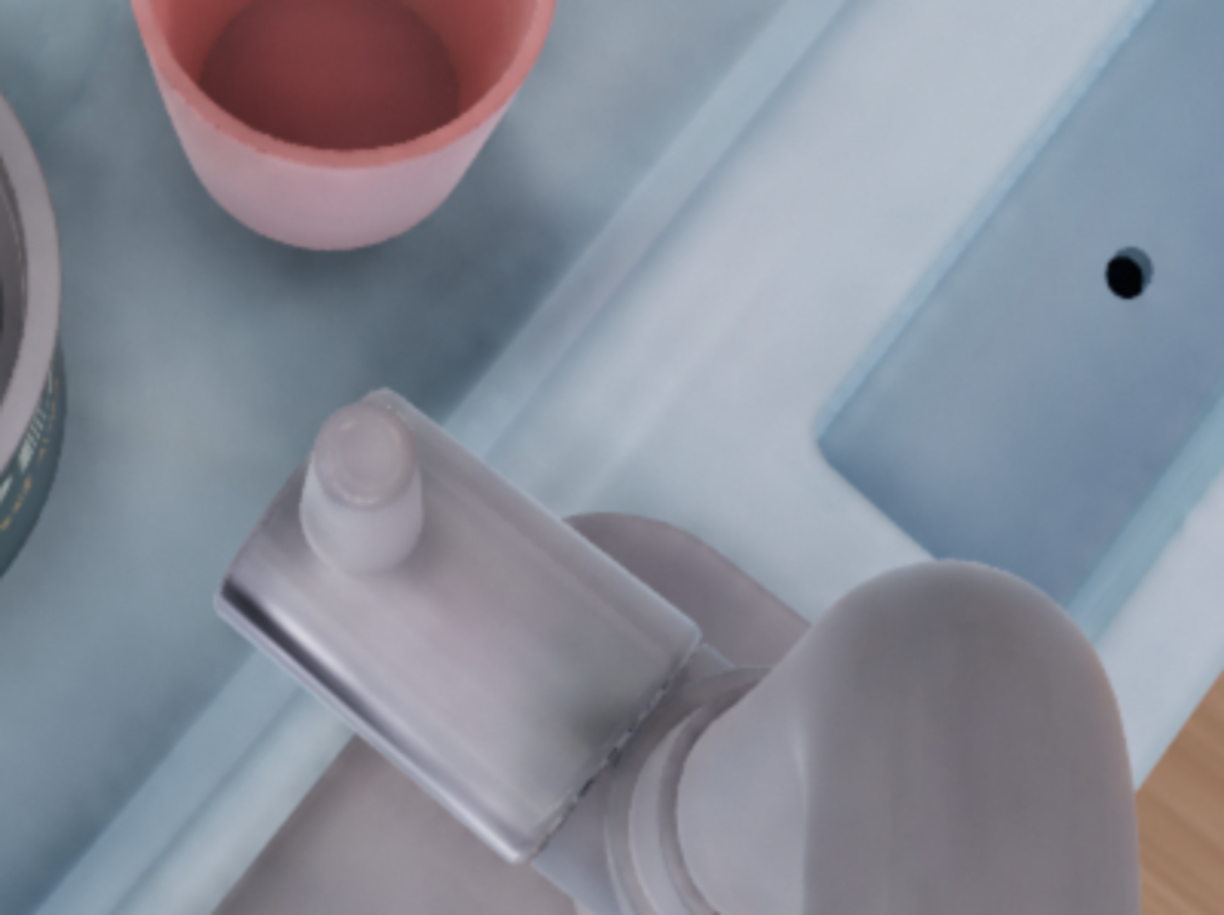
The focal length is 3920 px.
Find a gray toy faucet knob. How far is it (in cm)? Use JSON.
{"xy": [404, 593], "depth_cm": 32.1}
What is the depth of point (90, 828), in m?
0.416
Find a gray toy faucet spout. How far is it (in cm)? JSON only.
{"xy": [941, 727], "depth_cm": 22.0}
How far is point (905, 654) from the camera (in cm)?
22.7
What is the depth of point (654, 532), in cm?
36.6
